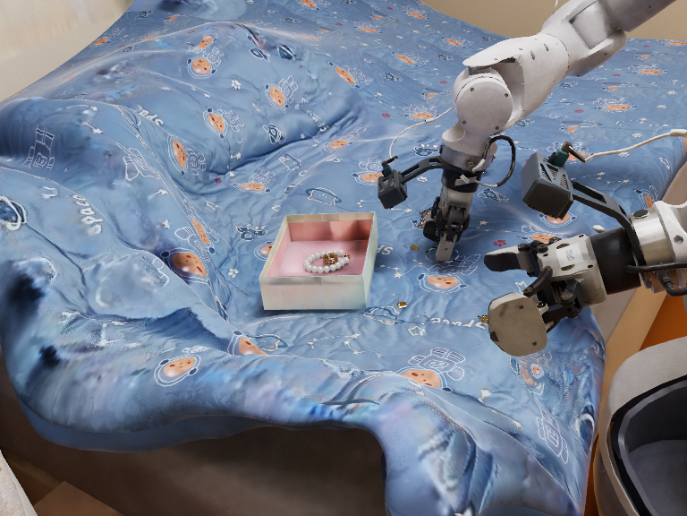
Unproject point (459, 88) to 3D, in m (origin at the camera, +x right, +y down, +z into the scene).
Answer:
(0.158, -0.232, 0.993)

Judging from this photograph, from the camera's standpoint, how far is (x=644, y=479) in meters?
1.187

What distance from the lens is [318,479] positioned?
89.5 cm

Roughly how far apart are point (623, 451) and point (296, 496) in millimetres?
599

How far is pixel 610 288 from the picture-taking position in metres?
0.652

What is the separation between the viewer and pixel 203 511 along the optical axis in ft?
3.099

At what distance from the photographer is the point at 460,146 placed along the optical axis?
101.5 cm

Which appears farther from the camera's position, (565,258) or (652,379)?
(652,379)

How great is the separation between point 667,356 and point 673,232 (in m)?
0.741

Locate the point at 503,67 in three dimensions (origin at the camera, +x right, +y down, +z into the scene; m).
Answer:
(0.228, -0.271, 1.036)

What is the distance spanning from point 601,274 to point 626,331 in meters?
1.064

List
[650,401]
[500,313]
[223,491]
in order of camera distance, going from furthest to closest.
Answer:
[650,401] > [223,491] > [500,313]

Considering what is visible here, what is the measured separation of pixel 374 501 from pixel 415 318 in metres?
0.252

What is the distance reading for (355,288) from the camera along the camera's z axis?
1020 mm

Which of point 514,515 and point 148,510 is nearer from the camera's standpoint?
point 514,515

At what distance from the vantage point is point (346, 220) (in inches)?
46.89

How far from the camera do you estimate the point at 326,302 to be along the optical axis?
40.84 inches
